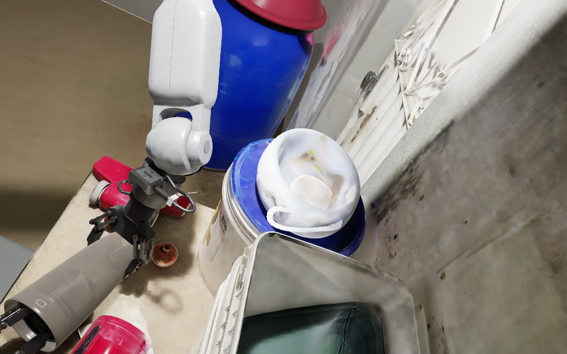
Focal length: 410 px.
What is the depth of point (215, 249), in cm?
79.6
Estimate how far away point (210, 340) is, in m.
0.511
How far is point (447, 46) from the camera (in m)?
1.176
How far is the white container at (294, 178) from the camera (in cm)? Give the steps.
True span ≈ 18.1 cm
Edge pixels: (257, 166), (358, 200)
Span in the image = sqrt((358 - 257)^2 + (200 - 166)^2) = 107 px
Depth = focal length * true span / span in the image = 410 * 18.1 / 107 = 69.4 cm
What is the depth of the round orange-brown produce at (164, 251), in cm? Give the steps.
True span ≈ 4.9 cm
Edge pixels: (164, 242), (164, 266)
Span in the image = 266 - 242 = 24 px
Depth = focal length * true span / span in the image = 410 * 4.9 / 24 = 83.7 cm
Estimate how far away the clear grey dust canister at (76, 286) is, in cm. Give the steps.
True span ≈ 9.5 cm
Edge pixels: (57, 266), (96, 307)
Span in the image = sqrt((96 - 57)^2 + (307 - 266)^2) = 57 px
Depth = focal length * true span / span in the image = 410 * 9.5 / 57 = 68.3 cm
